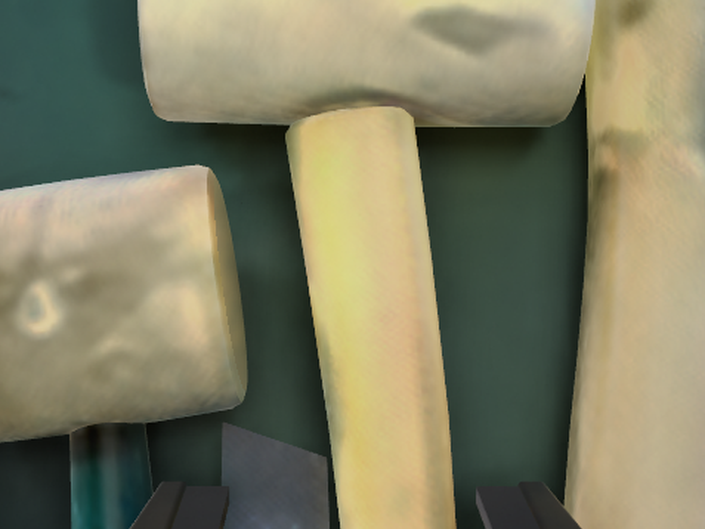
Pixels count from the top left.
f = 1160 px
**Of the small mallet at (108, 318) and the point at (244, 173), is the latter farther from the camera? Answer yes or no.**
Yes.

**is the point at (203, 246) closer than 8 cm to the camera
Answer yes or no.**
No.

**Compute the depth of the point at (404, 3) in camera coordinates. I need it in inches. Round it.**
8 in.

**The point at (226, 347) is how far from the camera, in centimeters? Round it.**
20 cm.

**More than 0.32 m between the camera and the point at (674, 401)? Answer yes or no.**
No.

